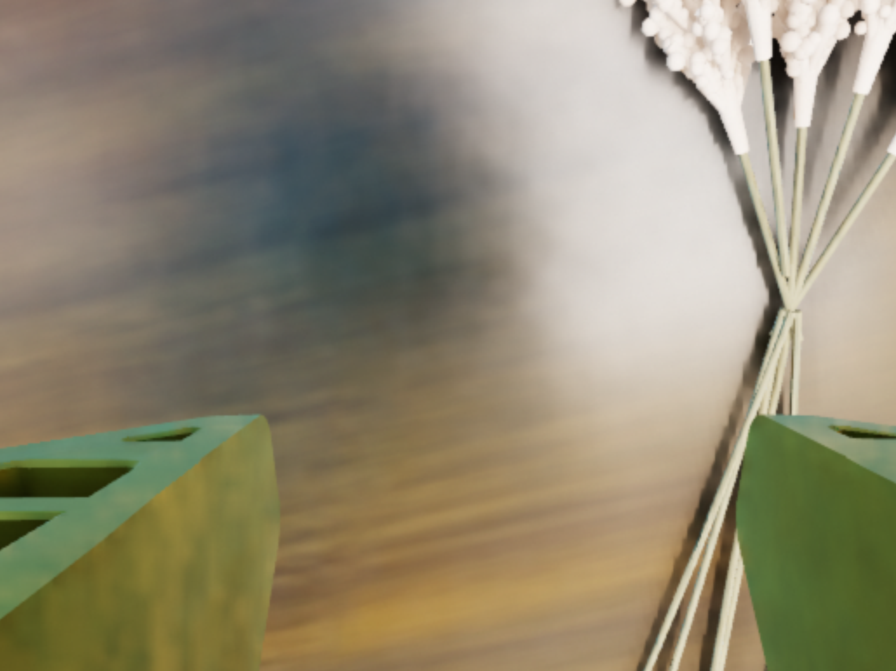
Q1. For the spot at (232, 106), what's the left/right correction for the gripper? Measure in millimeters.
A1. 59 mm to the left.

Q2. For the spot at (848, 251), what's the left/right correction for the gripper? Measure in millimeters.
A2. 88 mm to the right.

Q3. For the spot at (568, 245), what's the left/right correction for the gripper? Measure in millimeters.
A3. 20 mm to the right.

Q4. How far past the fingertips, in the pointing direction, is the spot at (232, 106)? Measure in millimeters.
A4. 127 mm.

